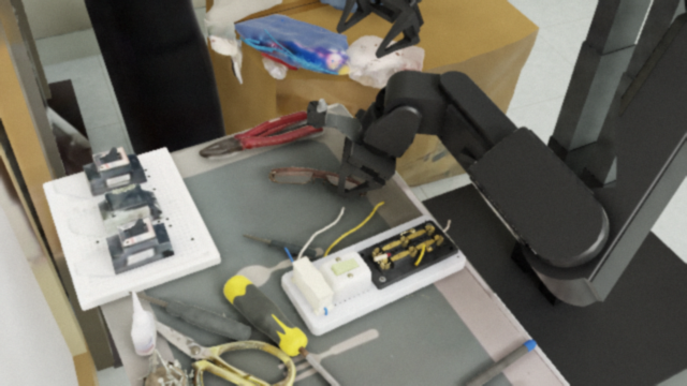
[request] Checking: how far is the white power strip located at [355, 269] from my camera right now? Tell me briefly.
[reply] The camera is 899 millimetres from the white power strip located at [355, 269].
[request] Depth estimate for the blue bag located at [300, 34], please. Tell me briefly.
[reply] The depth is 1610 millimetres.
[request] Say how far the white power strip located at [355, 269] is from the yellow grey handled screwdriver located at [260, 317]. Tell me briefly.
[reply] It comes to 132 millimetres.
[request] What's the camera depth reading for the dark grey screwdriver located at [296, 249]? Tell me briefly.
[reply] That's 964 millimetres.
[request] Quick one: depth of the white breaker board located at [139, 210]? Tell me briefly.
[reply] Roughly 957 millimetres from the viewpoint.
